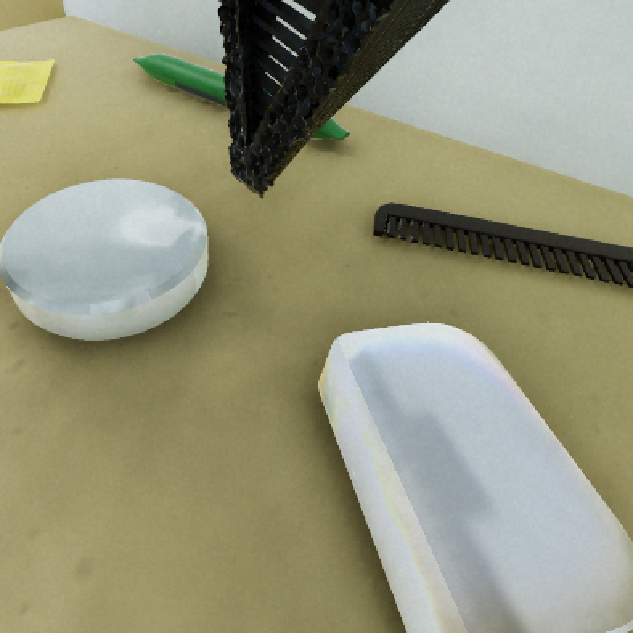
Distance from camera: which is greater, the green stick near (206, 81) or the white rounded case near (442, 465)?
The green stick.

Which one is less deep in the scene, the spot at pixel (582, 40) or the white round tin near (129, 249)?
The white round tin near (129, 249).

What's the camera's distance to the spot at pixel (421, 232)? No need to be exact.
17 cm.

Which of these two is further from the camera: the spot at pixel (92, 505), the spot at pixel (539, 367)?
The spot at pixel (539, 367).

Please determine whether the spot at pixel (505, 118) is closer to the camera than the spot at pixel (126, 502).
Nope.

